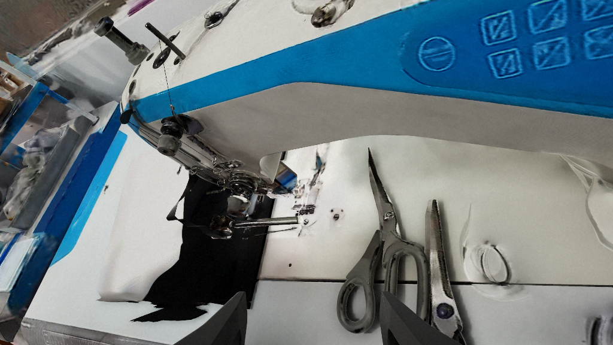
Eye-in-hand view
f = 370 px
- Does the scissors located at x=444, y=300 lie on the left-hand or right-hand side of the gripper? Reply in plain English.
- Pretty sure it's right.
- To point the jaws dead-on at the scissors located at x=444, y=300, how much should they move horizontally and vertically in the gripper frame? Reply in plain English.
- Go 10.1 cm right and 8.6 cm down.
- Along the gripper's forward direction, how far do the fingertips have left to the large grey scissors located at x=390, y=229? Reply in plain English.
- About 17.3 cm along the axis.
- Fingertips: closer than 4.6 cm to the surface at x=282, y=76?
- no
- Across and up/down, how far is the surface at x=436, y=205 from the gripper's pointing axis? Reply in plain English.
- The gripper should go 10.9 cm right and 4.0 cm down.
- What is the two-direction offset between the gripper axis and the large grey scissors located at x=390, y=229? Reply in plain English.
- Shift 7.3 cm right and 6.6 cm down.
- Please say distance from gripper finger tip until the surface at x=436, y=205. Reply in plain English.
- It's 20.4 cm.
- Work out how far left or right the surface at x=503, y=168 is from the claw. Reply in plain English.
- 16.4 cm right, roughly.
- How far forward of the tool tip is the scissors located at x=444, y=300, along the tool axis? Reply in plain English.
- Close to 10.3 cm.
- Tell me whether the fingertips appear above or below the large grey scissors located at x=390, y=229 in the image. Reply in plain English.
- The fingertips appear below the large grey scissors located at x=390, y=229 in the image.
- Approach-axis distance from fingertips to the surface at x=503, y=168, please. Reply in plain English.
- 17.2 cm more.
